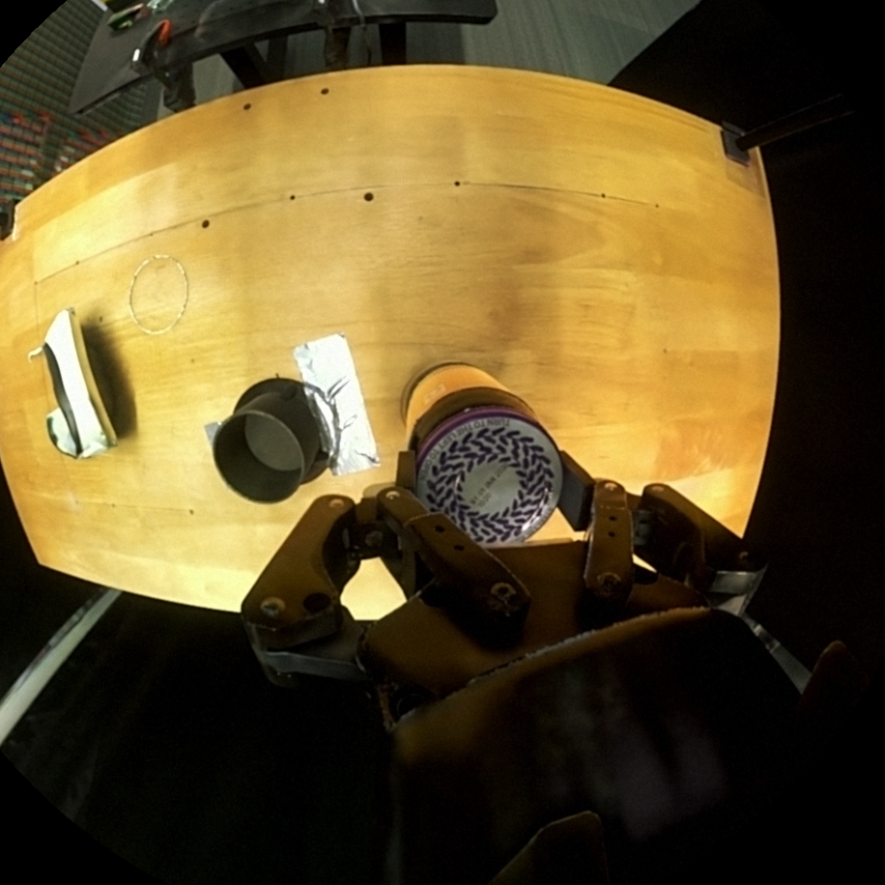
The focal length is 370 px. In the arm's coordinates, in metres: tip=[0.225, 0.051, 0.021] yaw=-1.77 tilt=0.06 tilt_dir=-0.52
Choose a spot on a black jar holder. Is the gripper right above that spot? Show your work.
Black jar holder: pixel (276, 466)
Spot straight below the gripper: (455, 412)
Gap right in the image ≈ -0.160 m
Gap up in the image ≈ -0.066 m
Image right, in the arm's axes = (cos(yaw), sin(yaw)) = (cos(-1.77), sin(-1.77)) = (-0.198, -0.980)
Image up, in the arm's axes = (-sin(yaw), cos(yaw)) = (0.980, -0.198)
Move = gap right * image right + gap up * image up = -0.160 * (-0.198, -0.980) + (-0.066) * (0.980, -0.198) = (-0.033, 0.170) m
Goal = tip + move = (0.225, 0.051) + (-0.033, 0.170) = (0.192, 0.221) m
Distance to move = sqrt((-0.033)^2 + 0.170^2) = 0.173 m
Lined up (within 0.02 m)? 0.173 >= 0.02, so no
